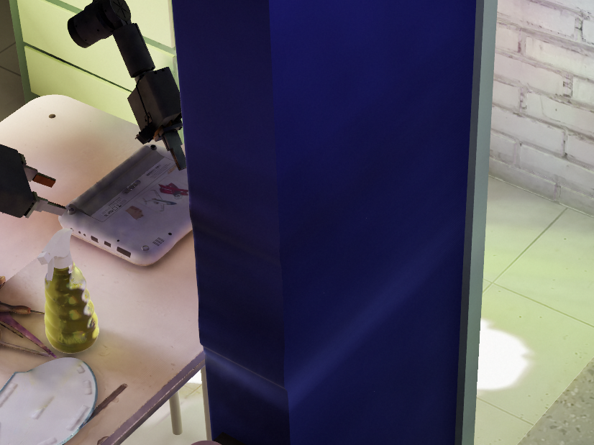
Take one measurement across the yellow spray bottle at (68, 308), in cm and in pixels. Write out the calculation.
Physical size ≈ 7.7 cm
Edges: (44, 316), (92, 301)
Size in pixels = sqrt((92 - 44)^2 + (316 - 301)^2) = 50 px
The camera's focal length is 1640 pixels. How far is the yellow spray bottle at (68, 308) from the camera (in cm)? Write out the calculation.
Distance from the camera = focal length * physical size / size in pixels = 1640 * 7.7 / 50 = 252.6 cm
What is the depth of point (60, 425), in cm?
244.7
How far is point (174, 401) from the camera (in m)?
3.376
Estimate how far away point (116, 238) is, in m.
2.741
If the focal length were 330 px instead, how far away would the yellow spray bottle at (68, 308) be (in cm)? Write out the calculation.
Distance from the camera = focal length * physical size / size in pixels = 330 * 7.7 / 50 = 50.8 cm
